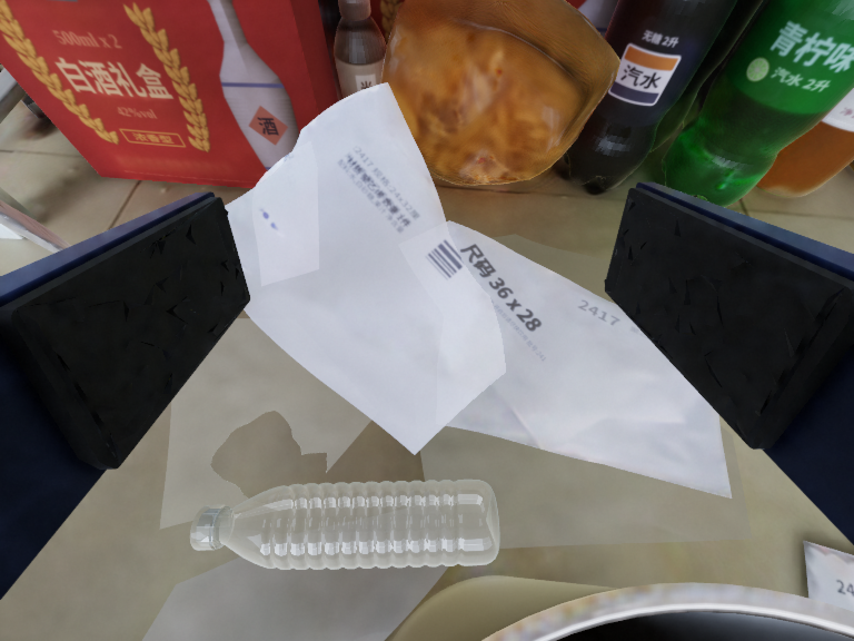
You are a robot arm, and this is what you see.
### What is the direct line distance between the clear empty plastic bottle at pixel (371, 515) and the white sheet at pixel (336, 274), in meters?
0.200

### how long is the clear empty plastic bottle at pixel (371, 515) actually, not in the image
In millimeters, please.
209

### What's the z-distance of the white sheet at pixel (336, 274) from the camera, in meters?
0.347

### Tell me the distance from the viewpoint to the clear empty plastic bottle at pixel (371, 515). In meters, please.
0.270

